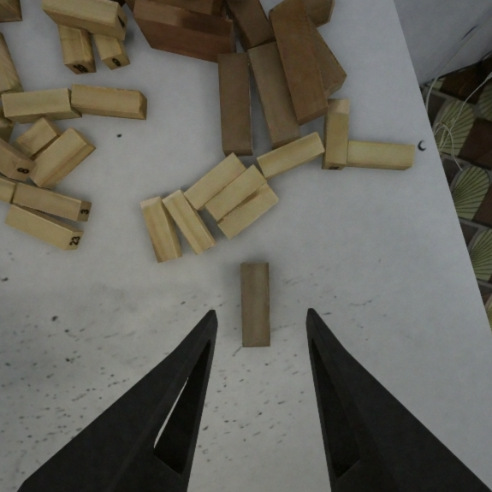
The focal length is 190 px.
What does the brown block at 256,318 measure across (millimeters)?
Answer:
approximately 22 mm
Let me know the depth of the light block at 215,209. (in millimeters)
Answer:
approximately 148 mm
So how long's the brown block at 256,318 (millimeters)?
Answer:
approximately 68 mm
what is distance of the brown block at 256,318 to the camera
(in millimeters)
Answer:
approximately 150 mm
